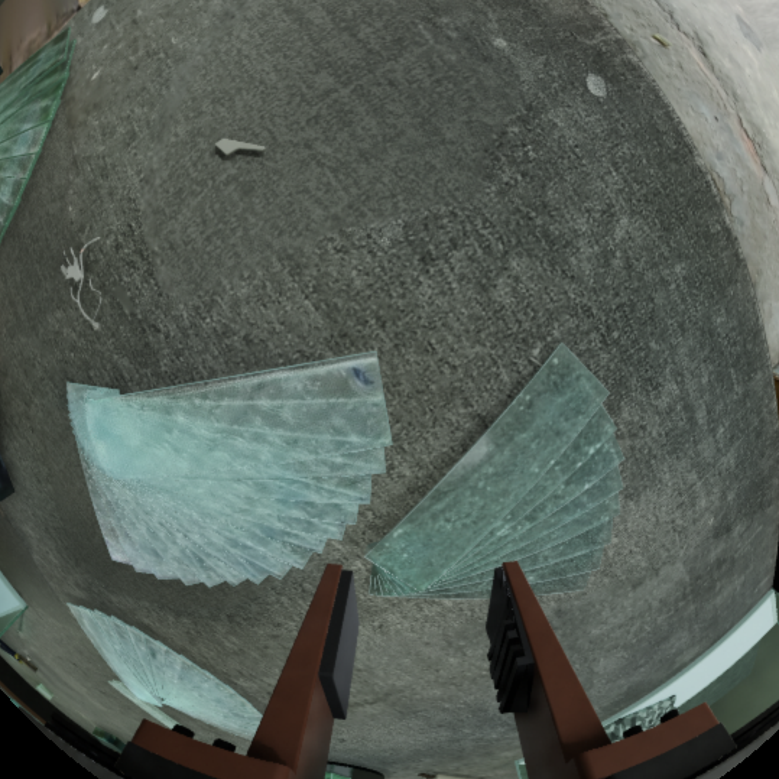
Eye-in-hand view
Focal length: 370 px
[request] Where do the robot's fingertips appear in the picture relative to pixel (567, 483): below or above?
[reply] below
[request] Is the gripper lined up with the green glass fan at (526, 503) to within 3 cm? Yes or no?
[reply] no
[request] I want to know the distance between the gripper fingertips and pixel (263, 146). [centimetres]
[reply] ~19 cm
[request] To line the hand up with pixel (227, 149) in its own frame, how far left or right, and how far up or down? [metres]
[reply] left: 0.09 m, up: 0.16 m
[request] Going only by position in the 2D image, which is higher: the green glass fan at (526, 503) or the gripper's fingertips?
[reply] the green glass fan at (526, 503)
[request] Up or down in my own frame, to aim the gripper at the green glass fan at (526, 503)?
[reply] down
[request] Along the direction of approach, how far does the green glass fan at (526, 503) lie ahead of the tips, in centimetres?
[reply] ~8 cm
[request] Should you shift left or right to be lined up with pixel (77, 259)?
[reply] left
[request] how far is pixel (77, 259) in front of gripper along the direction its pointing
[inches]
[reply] ~3 in
